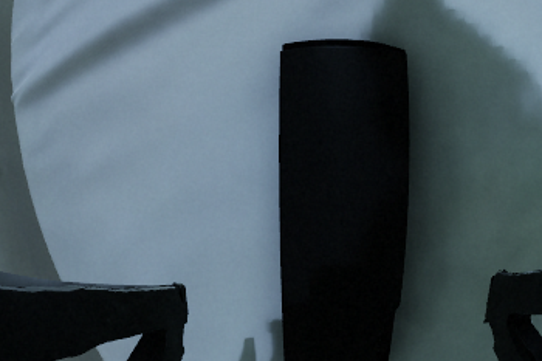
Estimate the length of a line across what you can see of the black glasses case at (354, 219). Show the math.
Physical span ≈ 5.0 cm
Endpoints: (278, 219), (407, 219)
Span in the image = 407 − 278 = 129 px
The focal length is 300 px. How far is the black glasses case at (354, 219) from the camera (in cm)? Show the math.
Depth = focal length × physical span ÷ span in the image = 300 × 5.0 ÷ 129 = 11.6 cm
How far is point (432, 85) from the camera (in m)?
0.130
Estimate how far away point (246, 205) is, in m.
0.140
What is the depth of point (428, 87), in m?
0.130
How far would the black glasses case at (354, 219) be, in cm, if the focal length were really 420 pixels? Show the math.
Depth = focal length × physical span ÷ span in the image = 420 × 5.0 ÷ 129 = 16.3 cm
